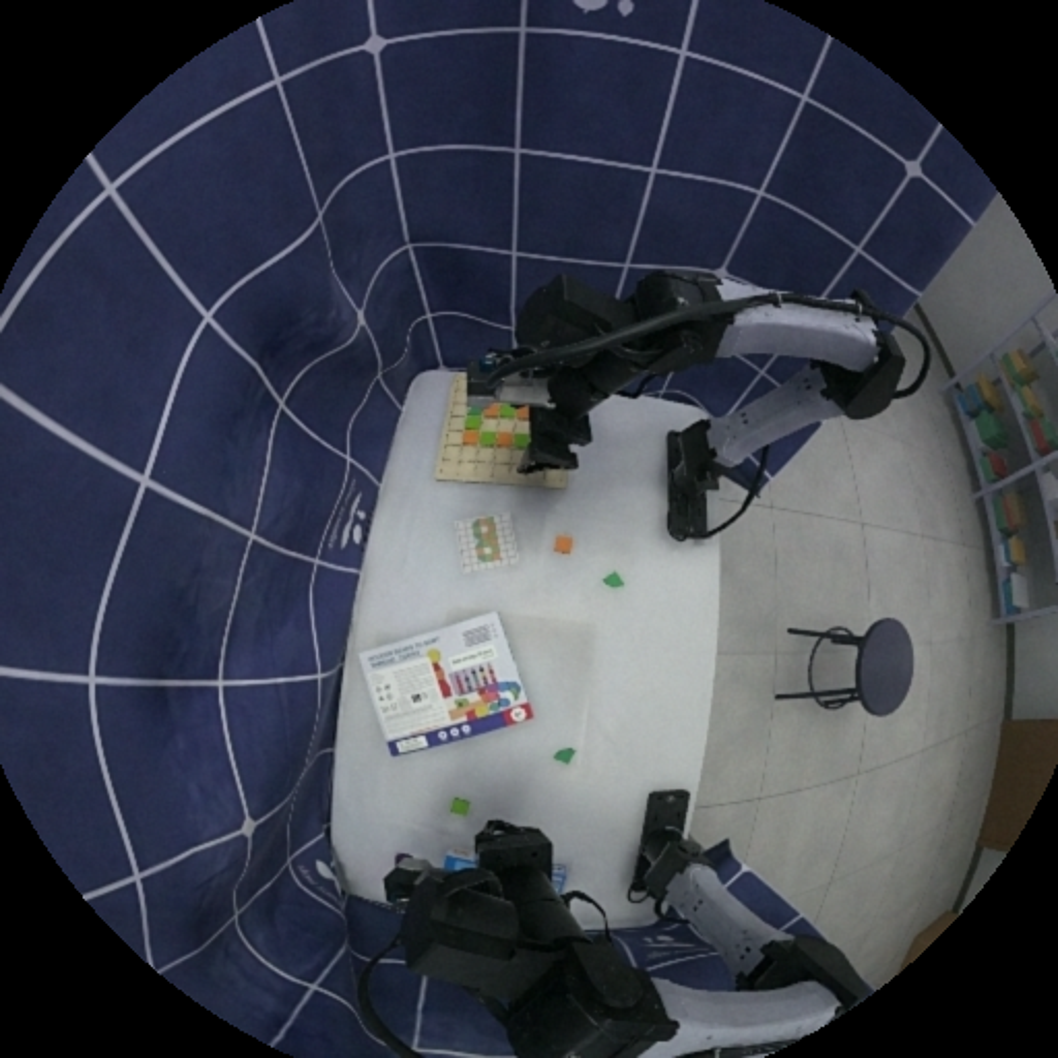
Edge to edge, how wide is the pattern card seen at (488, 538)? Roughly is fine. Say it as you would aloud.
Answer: nine centimetres
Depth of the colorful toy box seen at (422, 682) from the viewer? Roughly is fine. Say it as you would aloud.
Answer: fifty-three centimetres
